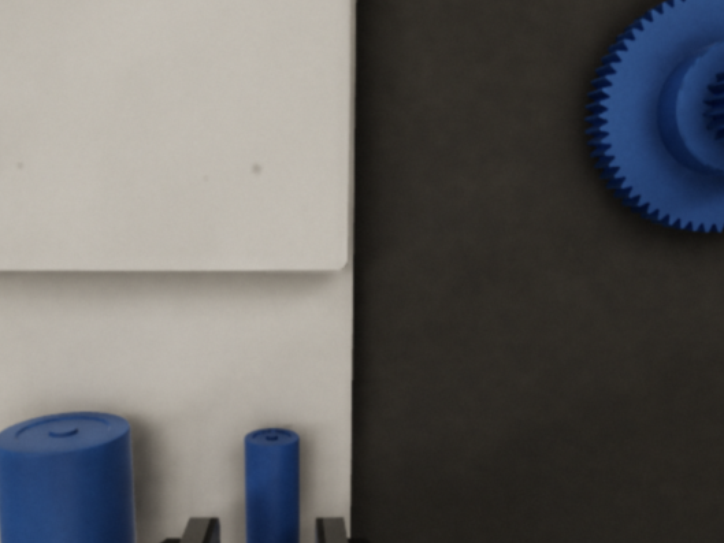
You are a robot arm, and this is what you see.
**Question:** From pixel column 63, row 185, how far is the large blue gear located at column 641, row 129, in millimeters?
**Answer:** Around 146mm

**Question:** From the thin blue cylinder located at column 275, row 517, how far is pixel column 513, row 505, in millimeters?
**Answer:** Around 71mm

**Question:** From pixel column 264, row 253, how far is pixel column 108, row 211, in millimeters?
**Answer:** Around 40mm

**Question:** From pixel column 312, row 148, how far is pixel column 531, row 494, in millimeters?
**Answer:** Around 117mm

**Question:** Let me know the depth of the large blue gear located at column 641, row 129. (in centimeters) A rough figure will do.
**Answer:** Around 20cm

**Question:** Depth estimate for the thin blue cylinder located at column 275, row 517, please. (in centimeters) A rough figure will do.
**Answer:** Around 19cm

